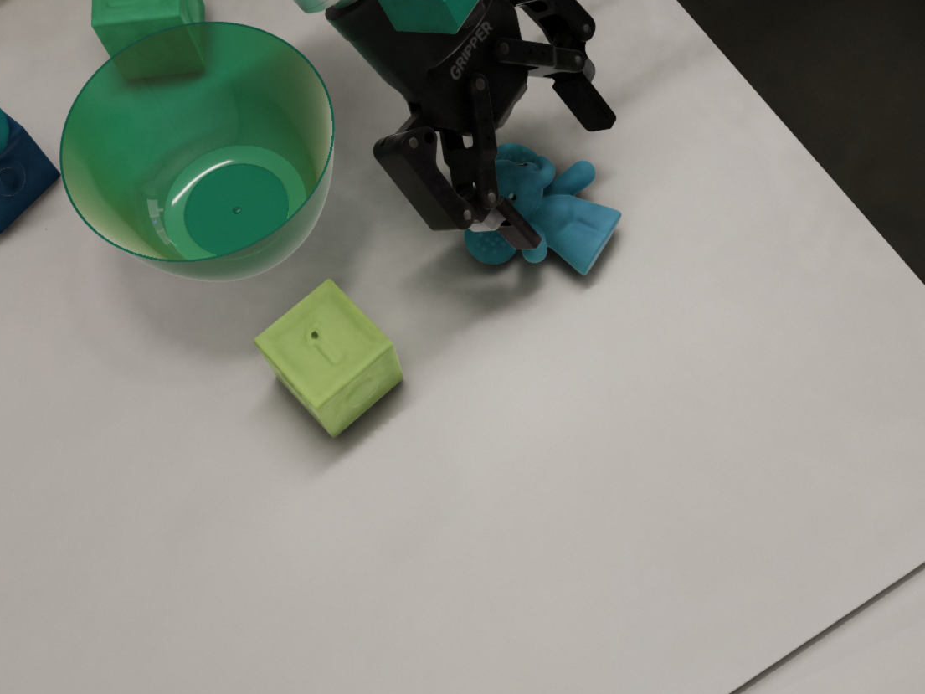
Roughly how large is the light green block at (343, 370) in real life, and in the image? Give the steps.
Actual size ≈ 7.3 cm
Edges: (290, 309), (373, 404)
Apparent size = √((373 - 290)² + (404 - 309)²) = 126 px
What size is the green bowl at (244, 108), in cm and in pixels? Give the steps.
Actual size ≈ 15.6 cm
Edges: (67, 114), (330, 180)
Apparent size = √((330 - 67)² + (180 - 114)²) = 271 px
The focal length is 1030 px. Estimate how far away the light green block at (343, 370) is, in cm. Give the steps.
Distance from the camera = focal length · actual size / apparent size = 1030 · 7.3 / 126 = 59.7 cm
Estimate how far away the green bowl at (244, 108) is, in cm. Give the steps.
Distance from the camera = focal length · actual size / apparent size = 1030 · 15.6 / 271 = 59.3 cm
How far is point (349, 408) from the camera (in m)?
0.573
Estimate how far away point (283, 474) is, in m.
0.584
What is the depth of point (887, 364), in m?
0.590
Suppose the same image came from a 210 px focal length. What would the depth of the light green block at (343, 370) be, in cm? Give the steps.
Distance from the camera = focal length · actual size / apparent size = 210 · 7.3 / 126 = 12.2 cm
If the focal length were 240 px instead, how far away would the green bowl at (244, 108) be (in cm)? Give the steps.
Distance from the camera = focal length · actual size / apparent size = 240 · 15.6 / 271 = 13.8 cm
